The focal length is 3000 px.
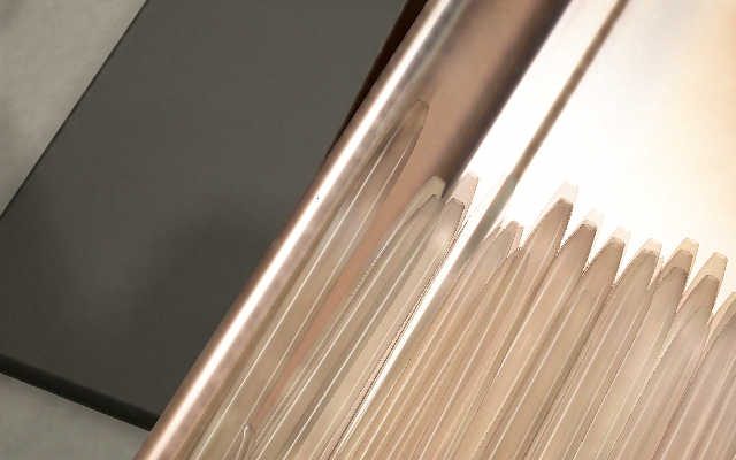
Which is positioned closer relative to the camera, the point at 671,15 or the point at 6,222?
the point at 671,15

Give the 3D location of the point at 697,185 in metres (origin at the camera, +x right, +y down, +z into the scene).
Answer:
(0.082, -0.011, 0.746)

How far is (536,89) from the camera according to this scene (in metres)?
0.783

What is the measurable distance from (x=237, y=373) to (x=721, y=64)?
14.7cm

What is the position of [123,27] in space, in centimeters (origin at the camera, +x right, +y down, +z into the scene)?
(-9.2, -7.6, 112.8)

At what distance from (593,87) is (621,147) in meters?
0.022

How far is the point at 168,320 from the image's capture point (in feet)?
3.387

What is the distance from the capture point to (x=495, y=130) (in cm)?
78.0

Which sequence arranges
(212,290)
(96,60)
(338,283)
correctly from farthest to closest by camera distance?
(96,60) > (212,290) > (338,283)

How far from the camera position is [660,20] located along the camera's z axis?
0.780 meters

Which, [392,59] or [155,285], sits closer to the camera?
[392,59]

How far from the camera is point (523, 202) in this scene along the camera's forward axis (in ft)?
2.499

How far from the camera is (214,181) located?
1.060 metres

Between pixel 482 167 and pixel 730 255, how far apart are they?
0.251ft

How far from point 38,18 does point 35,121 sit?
0.050m

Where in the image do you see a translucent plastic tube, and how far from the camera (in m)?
[570,319], 0.696 m

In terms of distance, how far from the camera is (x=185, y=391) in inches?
29.06

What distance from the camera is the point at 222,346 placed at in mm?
742
